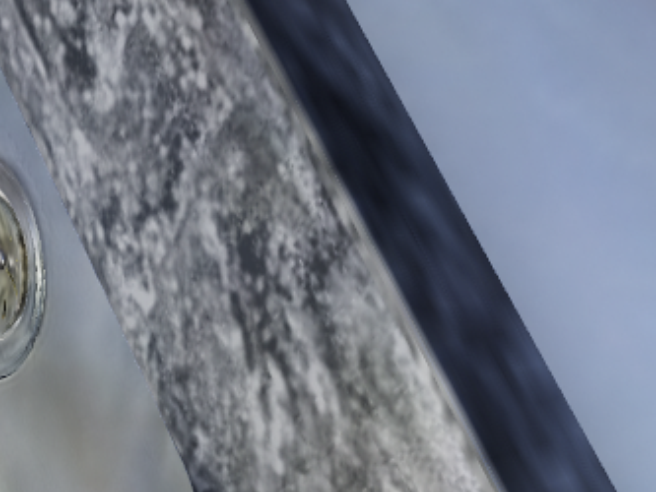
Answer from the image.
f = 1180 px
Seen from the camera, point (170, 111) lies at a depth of 30.1 cm.
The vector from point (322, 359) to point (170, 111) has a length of 7.6 cm.
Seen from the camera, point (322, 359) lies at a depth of 26.9 cm.
